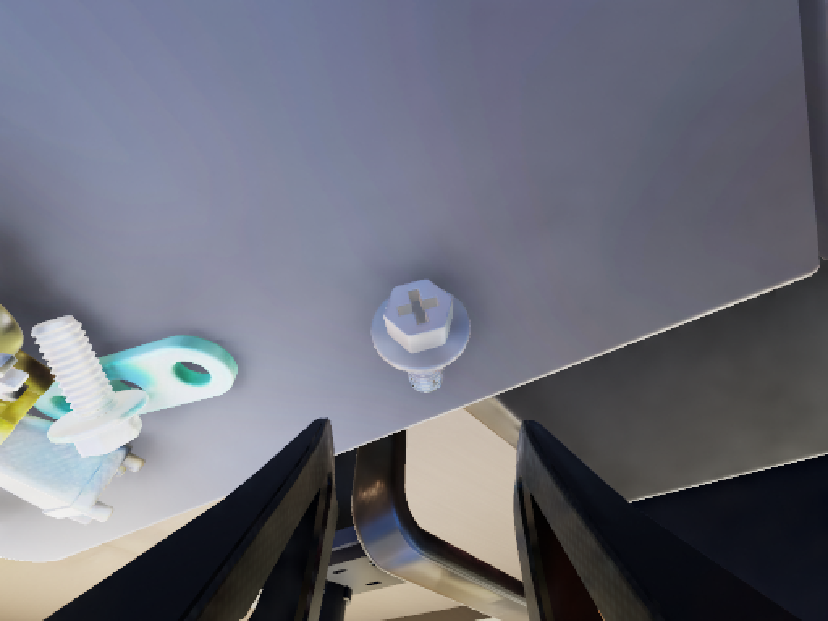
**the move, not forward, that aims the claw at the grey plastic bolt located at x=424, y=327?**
0.0 inches right, 0.4 inches up

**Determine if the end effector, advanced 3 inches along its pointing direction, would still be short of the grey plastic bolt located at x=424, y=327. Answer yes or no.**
no

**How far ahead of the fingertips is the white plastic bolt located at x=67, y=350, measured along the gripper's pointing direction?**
2.1 inches

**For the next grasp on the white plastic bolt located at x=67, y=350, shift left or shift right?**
left

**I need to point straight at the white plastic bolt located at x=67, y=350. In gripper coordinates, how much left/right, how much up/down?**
5.2 inches left, 0.4 inches down

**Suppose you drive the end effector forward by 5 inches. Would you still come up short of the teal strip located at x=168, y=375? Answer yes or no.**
no

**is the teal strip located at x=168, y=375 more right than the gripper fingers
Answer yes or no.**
no

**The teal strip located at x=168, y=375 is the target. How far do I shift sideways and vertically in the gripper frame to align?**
4.2 inches left, 1.2 inches down

